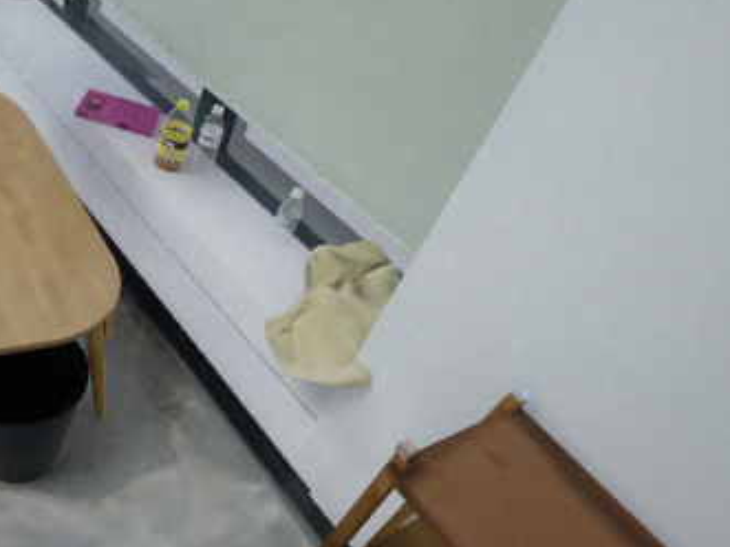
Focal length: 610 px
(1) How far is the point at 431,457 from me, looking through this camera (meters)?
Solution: 0.83 metres
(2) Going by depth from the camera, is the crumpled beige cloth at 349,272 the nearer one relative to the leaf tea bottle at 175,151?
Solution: yes
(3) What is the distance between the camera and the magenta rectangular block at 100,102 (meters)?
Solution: 1.78 metres
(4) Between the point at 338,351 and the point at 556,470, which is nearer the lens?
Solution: the point at 556,470
